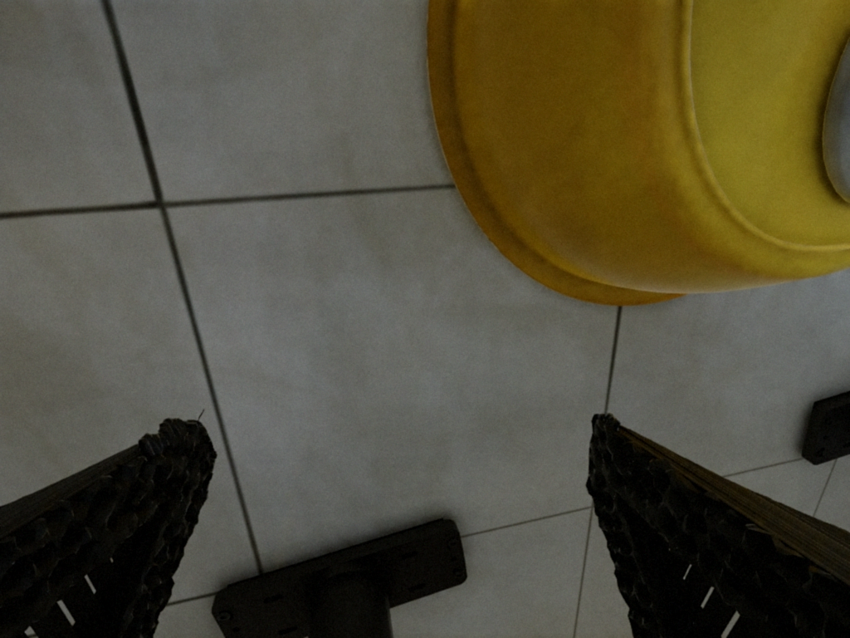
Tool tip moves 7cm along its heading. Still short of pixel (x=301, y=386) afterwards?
yes
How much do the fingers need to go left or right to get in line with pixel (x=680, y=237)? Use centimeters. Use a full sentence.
The horizontal offset in the image from the tool tip to pixel (x=680, y=237) is 12.1cm to the right.
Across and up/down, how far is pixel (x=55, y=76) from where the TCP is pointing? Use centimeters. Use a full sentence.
Pointing the fingers straight at pixel (x=55, y=76) calls for a shift of 16.7cm to the left and 8.5cm up.
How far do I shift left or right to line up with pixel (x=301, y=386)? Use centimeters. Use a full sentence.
Measured sideways from the fingers, the position of pixel (x=301, y=386) is 7.4cm to the left.
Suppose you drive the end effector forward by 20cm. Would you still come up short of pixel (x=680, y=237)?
no
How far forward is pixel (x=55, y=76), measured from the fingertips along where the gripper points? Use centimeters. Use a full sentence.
The approach depth from the fingertips to pixel (x=55, y=76) is about 16.0cm.
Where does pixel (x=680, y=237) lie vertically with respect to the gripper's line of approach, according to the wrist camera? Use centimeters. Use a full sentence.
In the wrist view, the vertical jog that puts the tool tip in line with pixel (x=680, y=237) is 2.1cm up.
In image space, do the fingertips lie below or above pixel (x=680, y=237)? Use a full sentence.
The fingertips appear below pixel (x=680, y=237) in the camera image.
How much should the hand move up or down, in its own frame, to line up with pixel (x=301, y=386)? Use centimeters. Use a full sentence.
For the arm to point straight at pixel (x=301, y=386), its up/down shift in the tool frame is 9.9cm down.
